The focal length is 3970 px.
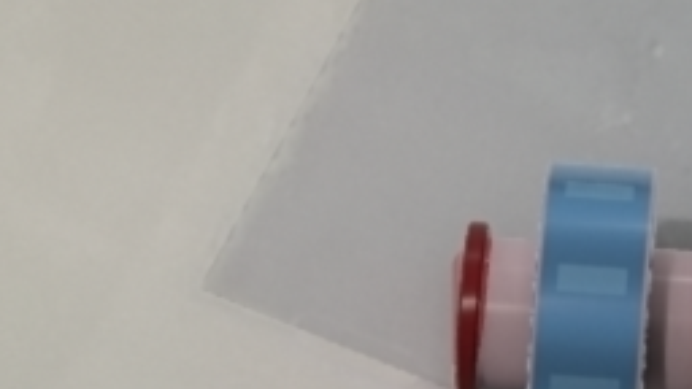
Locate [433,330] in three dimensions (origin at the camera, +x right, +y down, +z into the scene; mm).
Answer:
(22, 34, 984)

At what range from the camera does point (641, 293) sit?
898mm

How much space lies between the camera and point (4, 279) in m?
0.996

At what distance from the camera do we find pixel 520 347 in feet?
3.016

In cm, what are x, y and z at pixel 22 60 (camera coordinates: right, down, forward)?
(-8.3, -3.4, 102.5)

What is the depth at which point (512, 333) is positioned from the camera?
91.8 cm

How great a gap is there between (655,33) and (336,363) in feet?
0.403

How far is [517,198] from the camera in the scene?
1.000 meters

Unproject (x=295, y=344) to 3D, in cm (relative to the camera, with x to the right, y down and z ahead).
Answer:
(-1.2, 3.7, 98.5)

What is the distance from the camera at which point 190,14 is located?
1029 mm

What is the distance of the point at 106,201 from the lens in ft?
3.298

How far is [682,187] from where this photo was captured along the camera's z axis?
1000 millimetres

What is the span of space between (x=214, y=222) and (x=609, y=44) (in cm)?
11.2

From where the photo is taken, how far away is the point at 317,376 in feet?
3.217

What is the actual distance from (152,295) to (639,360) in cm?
14.9
